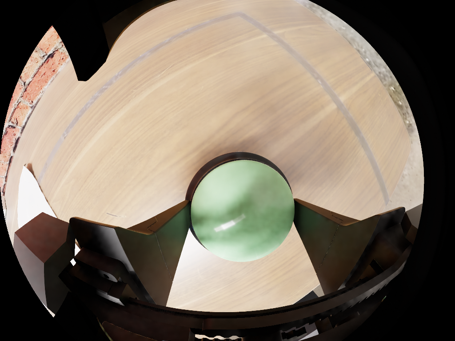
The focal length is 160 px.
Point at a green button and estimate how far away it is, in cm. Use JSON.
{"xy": [225, 200], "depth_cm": 8.9}
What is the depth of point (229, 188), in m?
0.091
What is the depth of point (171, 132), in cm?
18.4
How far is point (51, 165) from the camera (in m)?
0.173
